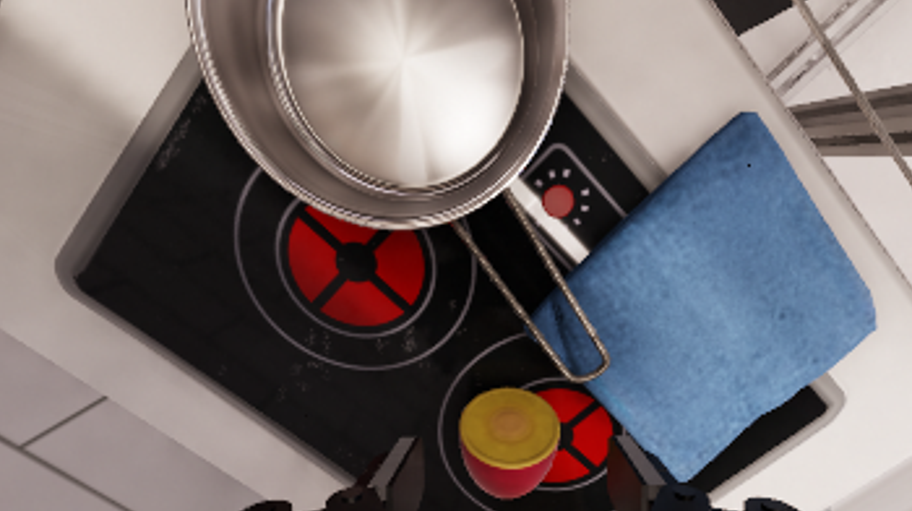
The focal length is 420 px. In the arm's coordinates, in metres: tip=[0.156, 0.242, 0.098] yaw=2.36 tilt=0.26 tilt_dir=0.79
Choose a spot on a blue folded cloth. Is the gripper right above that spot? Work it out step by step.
Blue folded cloth: at (691, 363)
Where the gripper would land: (514, 403)
Gap right in the image ≈ 0.072 m
Gap up in the image ≈ 0.021 m
Image right, in the arm's axes = (cos(yaw), sin(yaw)) = (cos(2.36), sin(2.36)) = (-0.710, 0.704)
Image up, in the arm's axes = (-sin(yaw), cos(yaw)) = (-0.704, -0.710)
Move = gap right × image right + gap up × image up = 0.072 × (-0.710, 0.704) + 0.021 × (-0.704, -0.710) = (-0.066, 0.036) m
Goal = tip + move = (0.156, 0.242) + (-0.066, 0.036) = (0.090, 0.278) m
Length of the move = √((-0.066)² + 0.036²) = 0.075 m
Lined up (within 0.02 m)? 0.075 ≥ 0.02, so no
